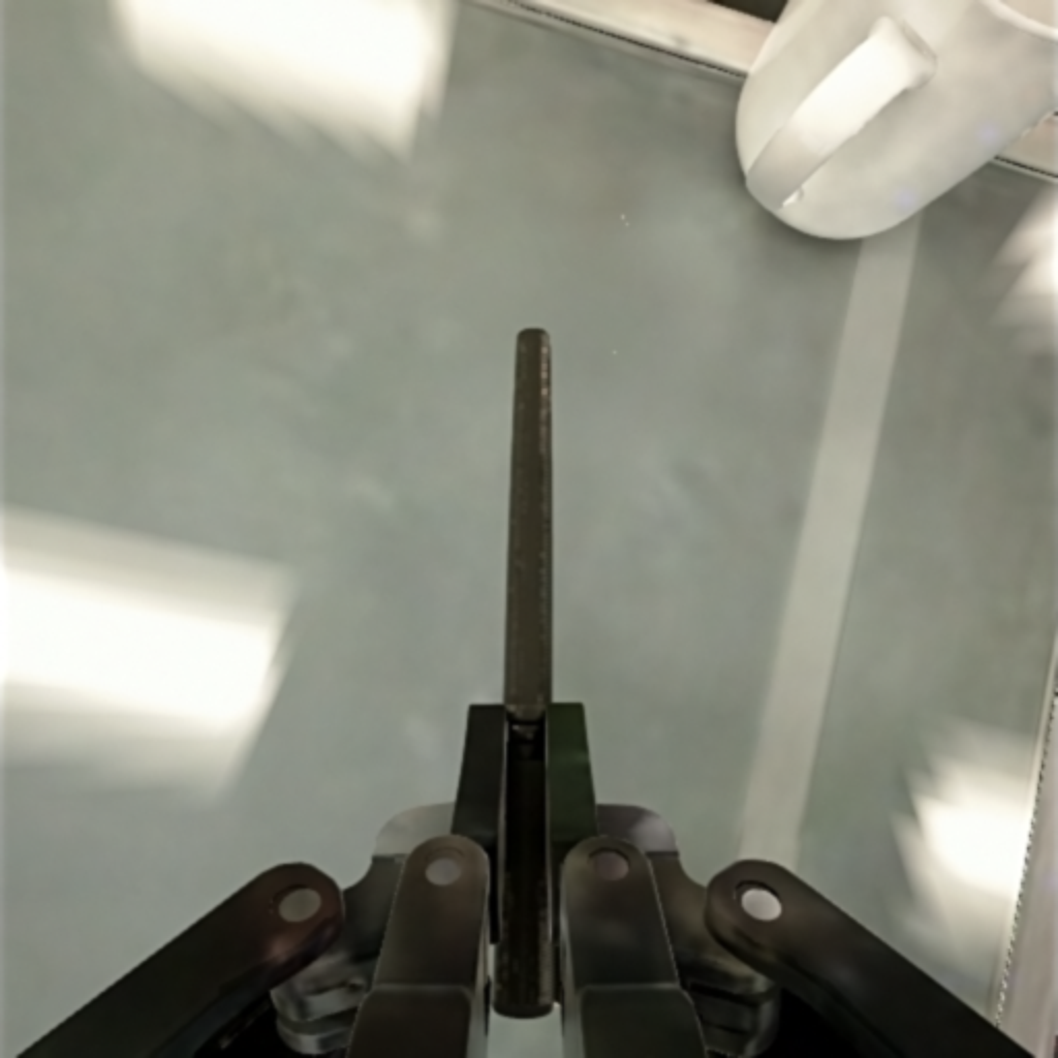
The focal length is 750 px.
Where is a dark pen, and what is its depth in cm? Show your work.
Location: (536, 598)
Opposite edges: (527, 329), (527, 704)
Size in pixels = 704 - 329 = 375 px
Real size ≈ 8.1 cm
Distance = focal length × real size / size in pixels = 750 × 8.1 / 375 = 16.2 cm
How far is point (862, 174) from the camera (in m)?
0.24
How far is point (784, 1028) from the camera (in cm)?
10.3
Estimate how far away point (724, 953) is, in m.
0.10
